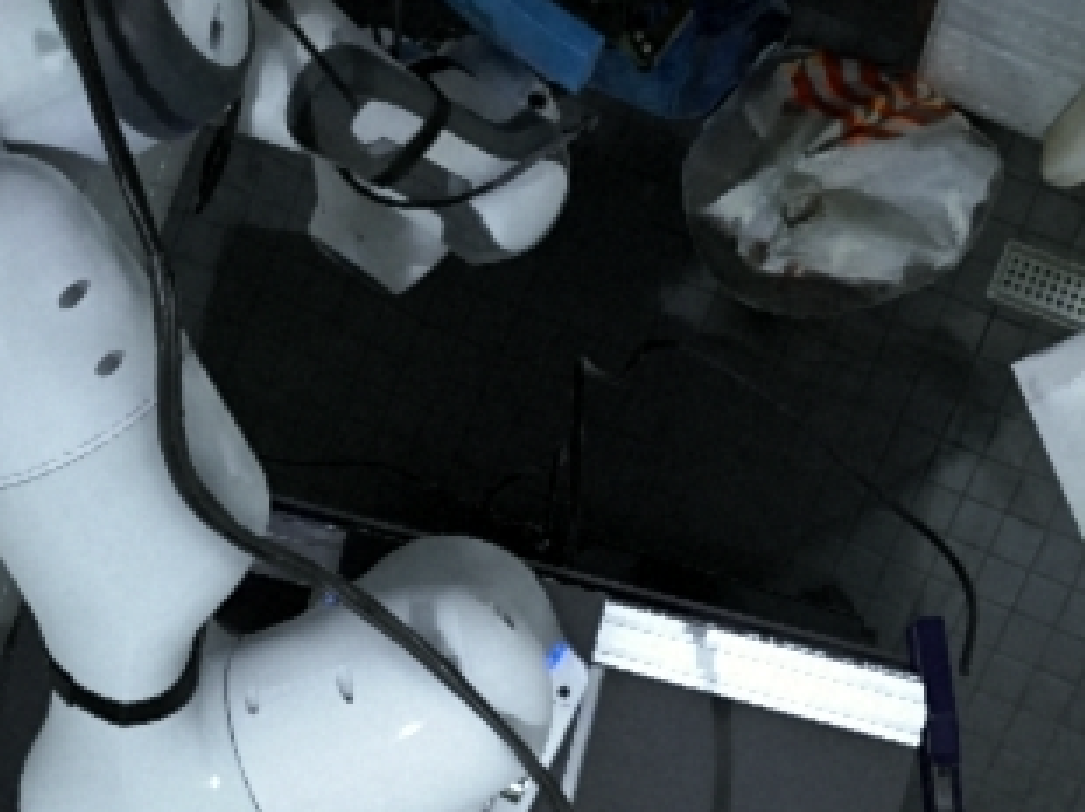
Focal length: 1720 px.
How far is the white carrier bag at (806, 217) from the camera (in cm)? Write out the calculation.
Actual span ≈ 31.6 cm
Opposite edges: (735, 293), (930, 86)
Span in the image = sqrt((930 - 735)^2 + (293 - 86)^2) = 284 px
Depth = focal length * actual span / span in the image = 1720 * 31.6 / 284 = 191.4 cm
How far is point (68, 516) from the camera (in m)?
0.670
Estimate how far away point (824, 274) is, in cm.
185.0
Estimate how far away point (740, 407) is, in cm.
201.6
